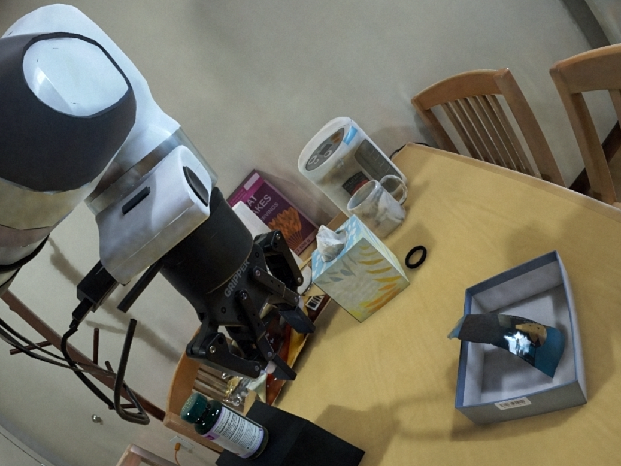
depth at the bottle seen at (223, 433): 36.7 cm
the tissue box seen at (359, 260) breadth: 17.7 cm
